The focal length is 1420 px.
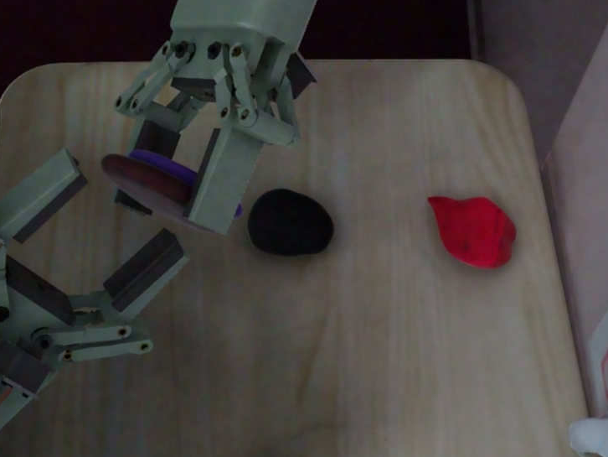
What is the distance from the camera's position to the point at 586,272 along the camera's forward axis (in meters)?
1.019

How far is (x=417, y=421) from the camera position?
3.241 ft

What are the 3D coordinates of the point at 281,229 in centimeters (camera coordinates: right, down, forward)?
(-1.6, 0.1, 102.3)

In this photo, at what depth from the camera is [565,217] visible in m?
1.069

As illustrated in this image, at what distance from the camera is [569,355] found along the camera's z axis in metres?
1.020

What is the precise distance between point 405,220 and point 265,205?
0.110 meters

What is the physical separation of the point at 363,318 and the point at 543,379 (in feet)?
0.439

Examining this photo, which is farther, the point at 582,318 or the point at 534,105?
the point at 534,105

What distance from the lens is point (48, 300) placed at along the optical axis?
77.5 centimetres

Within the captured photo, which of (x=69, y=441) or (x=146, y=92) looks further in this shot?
(x=69, y=441)

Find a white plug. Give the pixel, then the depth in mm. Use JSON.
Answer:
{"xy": [607, 435], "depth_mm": 925}

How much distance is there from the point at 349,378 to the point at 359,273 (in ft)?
0.273

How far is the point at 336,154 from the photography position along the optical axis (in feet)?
3.572

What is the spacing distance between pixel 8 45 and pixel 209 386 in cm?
108.1

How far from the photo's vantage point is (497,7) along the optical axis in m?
1.865

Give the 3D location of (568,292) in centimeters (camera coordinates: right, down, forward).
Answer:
(19.7, 4.7, 106.3)

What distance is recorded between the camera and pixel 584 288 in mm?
1023

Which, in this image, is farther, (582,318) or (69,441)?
(582,318)
